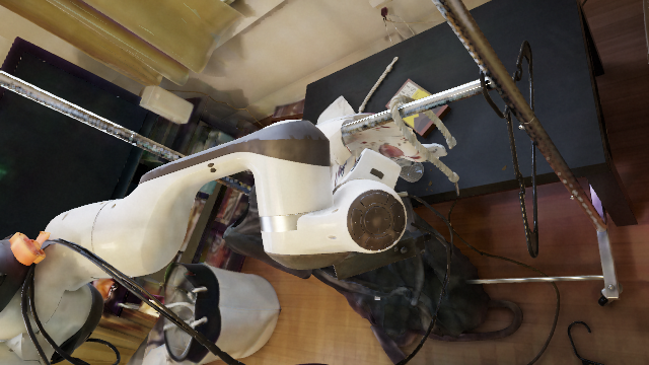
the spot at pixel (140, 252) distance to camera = 0.529 m
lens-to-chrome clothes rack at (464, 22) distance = 0.482 m
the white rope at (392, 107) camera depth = 0.665 m
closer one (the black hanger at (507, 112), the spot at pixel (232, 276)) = the black hanger at (507, 112)
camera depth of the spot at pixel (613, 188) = 0.942 m
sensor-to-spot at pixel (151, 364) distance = 2.051 m
